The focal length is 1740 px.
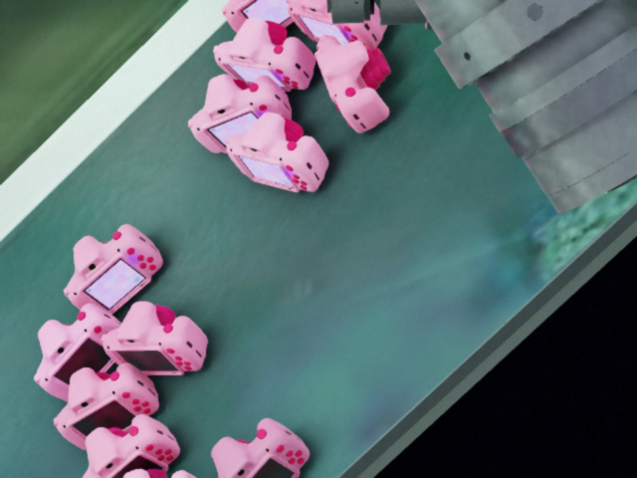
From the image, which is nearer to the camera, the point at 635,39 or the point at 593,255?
the point at 635,39

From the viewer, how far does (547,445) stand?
2056 millimetres

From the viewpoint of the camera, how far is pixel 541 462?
2.05 meters

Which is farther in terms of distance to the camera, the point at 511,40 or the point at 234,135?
the point at 234,135

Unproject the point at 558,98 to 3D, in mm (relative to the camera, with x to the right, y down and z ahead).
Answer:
(99, -58, 715)

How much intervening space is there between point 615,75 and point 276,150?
68.3cm

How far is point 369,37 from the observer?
1399 mm

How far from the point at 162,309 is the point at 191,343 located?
0.157ft

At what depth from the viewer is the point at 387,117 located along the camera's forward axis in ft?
4.55

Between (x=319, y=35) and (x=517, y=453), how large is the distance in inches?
31.41

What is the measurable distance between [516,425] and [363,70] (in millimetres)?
815

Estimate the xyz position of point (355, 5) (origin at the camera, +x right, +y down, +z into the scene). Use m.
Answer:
(0.022, -0.140, 1.045)

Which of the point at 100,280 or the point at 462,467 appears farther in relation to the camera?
the point at 462,467

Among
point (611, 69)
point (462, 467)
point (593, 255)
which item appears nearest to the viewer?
point (611, 69)

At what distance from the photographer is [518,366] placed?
6.916 ft

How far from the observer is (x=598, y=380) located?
2.05 metres

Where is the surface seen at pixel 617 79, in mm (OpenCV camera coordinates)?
(122, -65, 710)

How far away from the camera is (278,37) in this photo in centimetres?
143.4

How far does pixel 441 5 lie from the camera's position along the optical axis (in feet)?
2.40

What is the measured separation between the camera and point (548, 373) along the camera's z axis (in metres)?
2.09

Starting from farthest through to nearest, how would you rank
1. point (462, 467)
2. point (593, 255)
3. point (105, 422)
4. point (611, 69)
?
1. point (462, 467)
2. point (105, 422)
3. point (593, 255)
4. point (611, 69)

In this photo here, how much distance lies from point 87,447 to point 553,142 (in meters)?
0.72

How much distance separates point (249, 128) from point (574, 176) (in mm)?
722
